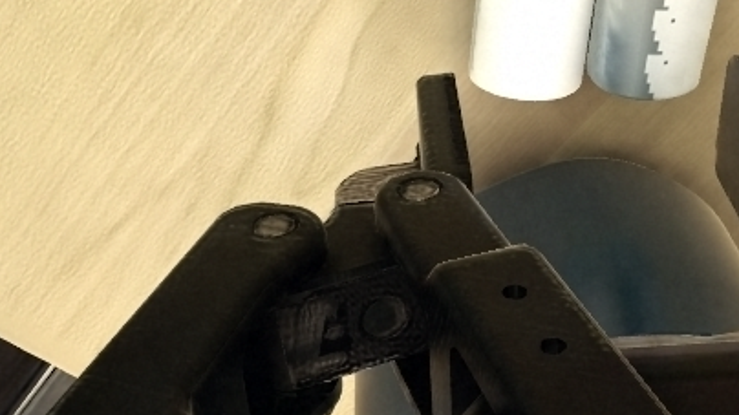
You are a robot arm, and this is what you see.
If you stretched a string from the spot at 374,99 straight to the spot at 128,117, how long would it be? Answer in cm. Round it. Return JSON.
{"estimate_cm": 7}
I need to know if the spot at 200,346 is closer than 20 centimeters to the camera. Return JSON.
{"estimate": true}
Please determine how far apart the spot at 544,295 and the spot at 492,103 are. Answer in cm. Round it. Return JSON.
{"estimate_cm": 21}
What is the distance between the spot at 200,346 and the spot at 569,178, measured point to point? Answer in cm. Round it. Return JSON.
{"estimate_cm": 21}
